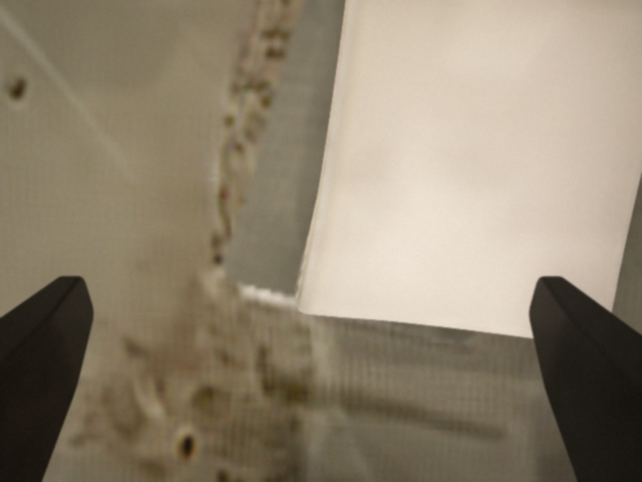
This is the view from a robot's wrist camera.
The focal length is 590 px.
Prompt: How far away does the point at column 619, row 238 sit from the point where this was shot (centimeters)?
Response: 15.7

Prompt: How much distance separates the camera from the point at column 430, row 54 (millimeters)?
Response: 153

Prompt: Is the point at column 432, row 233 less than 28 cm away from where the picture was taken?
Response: Yes

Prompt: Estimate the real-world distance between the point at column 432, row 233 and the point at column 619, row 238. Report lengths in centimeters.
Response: 5.0

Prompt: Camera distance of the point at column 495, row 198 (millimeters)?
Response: 156

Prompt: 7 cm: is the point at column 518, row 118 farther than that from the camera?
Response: Yes

